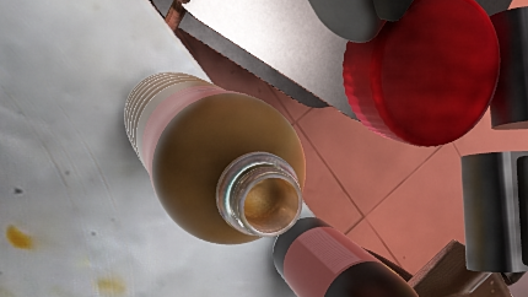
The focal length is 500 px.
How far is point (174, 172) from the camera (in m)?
0.21
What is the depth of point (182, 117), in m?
0.22
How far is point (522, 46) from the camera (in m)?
0.10
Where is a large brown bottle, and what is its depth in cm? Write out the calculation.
Position in the image: (186, 140)
Edge pixels: (152, 185), (287, 120)
Size in pixels = sqrt((287 - 152)^2 + (185 - 120)^2) = 150 px
Actual size: about 6.8 cm
Depth = focal length * actual size / size in pixels = 500 * 6.8 / 150 = 22.7 cm
